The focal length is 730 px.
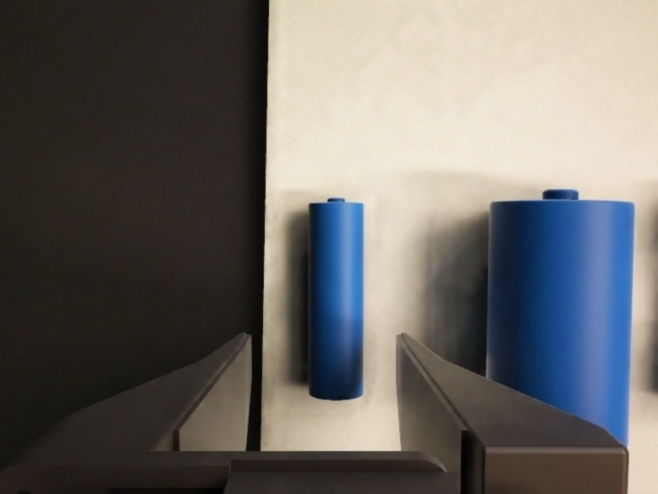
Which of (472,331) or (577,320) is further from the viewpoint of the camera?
(472,331)

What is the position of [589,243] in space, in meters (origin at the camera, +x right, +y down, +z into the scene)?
(0.057, -0.001, 0.161)

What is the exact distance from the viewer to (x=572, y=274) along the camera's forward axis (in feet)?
0.528

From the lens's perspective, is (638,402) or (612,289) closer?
(612,289)

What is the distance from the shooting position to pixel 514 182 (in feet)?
0.636

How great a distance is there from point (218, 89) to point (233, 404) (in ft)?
0.301

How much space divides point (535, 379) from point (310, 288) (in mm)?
59

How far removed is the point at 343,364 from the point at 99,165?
0.088 meters

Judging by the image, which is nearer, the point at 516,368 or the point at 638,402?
the point at 516,368

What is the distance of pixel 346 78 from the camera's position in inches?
7.63

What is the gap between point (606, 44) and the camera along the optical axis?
19.2 centimetres

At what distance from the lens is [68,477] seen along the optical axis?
0.309 feet

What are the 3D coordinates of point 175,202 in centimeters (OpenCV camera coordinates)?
(-4.3, -1.2, 20.3)

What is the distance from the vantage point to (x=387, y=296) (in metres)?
0.196

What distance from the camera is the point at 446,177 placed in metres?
0.194

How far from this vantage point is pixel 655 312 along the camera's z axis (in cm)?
19.4

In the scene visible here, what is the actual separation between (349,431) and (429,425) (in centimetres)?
6.8
